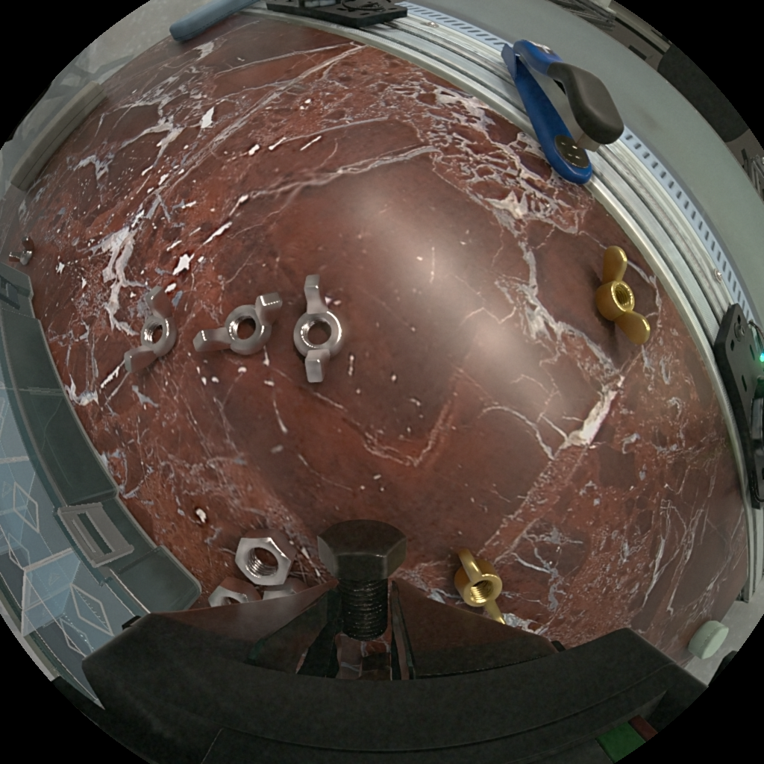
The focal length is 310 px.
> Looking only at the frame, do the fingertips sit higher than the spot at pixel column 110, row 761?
Yes.
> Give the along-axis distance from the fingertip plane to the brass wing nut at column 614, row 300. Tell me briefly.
About 0.012m along the axis.
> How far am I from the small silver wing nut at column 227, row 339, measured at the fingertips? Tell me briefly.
My estimate: 0.113m.
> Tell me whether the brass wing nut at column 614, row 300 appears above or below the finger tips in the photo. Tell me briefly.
The brass wing nut at column 614, row 300 appears above the finger tips in the photo.
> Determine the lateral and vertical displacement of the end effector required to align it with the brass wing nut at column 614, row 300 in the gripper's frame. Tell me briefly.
You'd move 0.120m right and 0.118m up.
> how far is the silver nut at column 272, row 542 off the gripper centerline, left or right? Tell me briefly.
It comes to 0.038m left.
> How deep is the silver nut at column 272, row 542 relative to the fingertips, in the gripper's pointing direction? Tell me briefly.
Looks like 0.017m.
